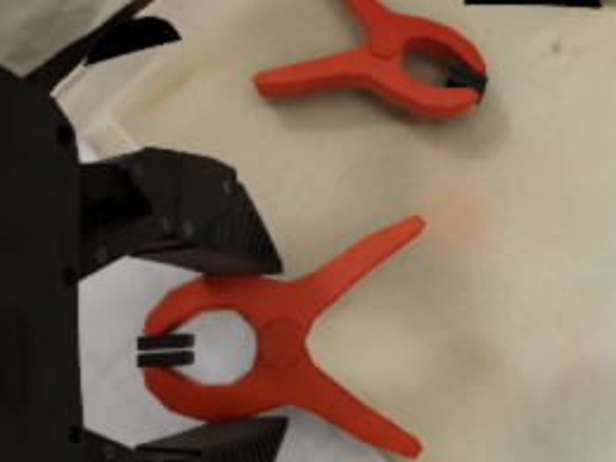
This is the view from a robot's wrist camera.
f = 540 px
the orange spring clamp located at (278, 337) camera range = 19.4 cm
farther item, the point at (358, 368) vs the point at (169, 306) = The point at (358, 368)
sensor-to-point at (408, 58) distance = 28.6 cm
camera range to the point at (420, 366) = 25.2 cm
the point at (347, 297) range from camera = 25.9 cm
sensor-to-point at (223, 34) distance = 28.7 cm
